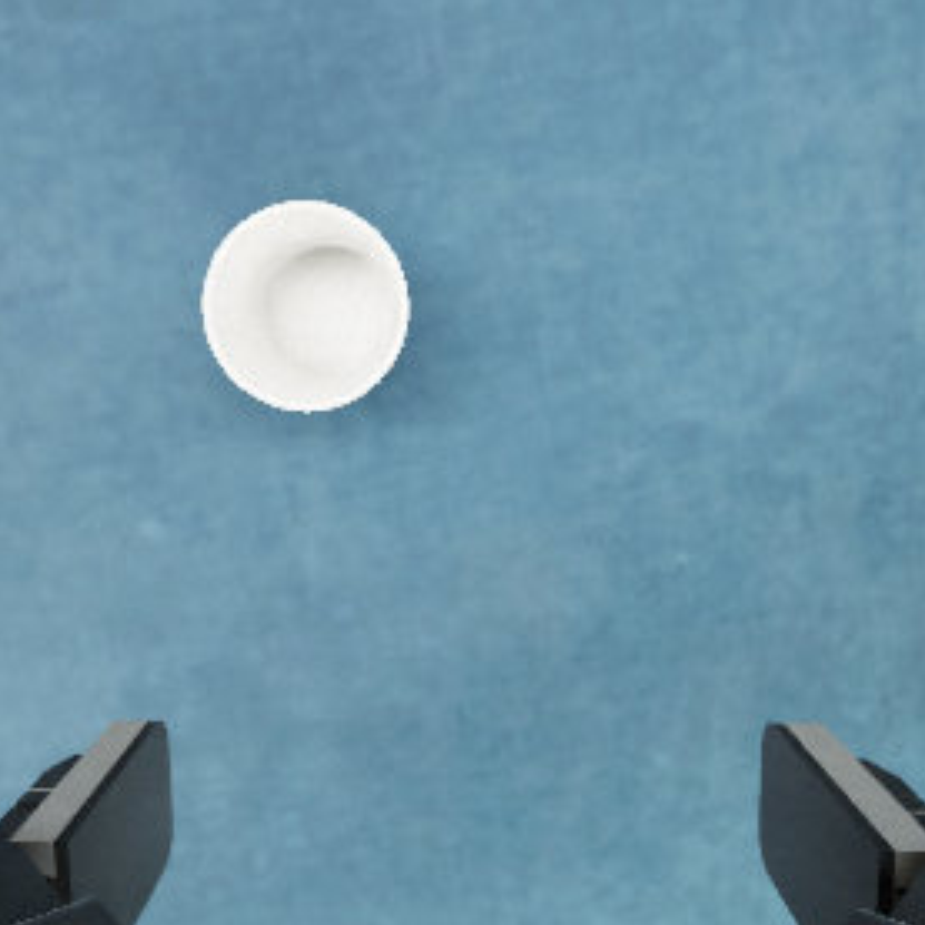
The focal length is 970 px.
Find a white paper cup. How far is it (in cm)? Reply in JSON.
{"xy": [342, 322], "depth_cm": 42.1}
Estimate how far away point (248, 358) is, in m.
0.375
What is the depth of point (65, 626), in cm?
45.6
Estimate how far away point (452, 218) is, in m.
0.417
